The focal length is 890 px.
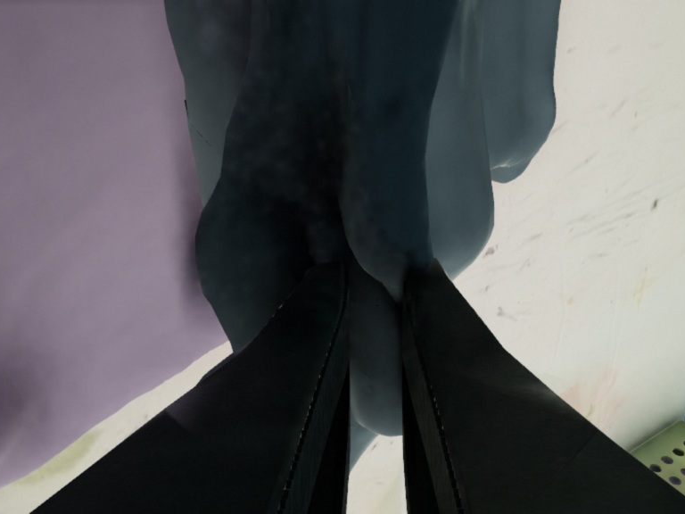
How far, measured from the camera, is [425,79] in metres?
0.110

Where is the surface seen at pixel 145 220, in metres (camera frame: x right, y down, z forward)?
(-0.048, -0.009, 0.219)

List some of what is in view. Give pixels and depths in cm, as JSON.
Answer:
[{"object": "green plastic basket", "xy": [674, 438], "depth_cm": 62.8}]

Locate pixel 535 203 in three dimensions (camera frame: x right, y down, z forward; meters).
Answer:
(0.086, -0.024, 0.393)

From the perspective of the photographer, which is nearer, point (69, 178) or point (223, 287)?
point (223, 287)

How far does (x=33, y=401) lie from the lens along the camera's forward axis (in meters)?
0.223

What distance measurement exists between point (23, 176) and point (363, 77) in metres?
0.112

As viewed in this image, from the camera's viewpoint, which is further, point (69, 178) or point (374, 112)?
point (69, 178)

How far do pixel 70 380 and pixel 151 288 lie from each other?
0.103 feet

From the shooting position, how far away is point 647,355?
56.0 centimetres

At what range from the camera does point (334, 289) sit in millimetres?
103

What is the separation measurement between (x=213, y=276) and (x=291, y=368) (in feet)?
0.119

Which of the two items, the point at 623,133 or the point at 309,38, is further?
the point at 623,133

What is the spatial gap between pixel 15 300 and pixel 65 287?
0.044 ft

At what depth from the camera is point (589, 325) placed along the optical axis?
1.590 ft

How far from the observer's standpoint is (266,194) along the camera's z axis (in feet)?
0.365

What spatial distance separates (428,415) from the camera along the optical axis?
0.254 feet

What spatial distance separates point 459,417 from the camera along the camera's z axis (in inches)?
2.78
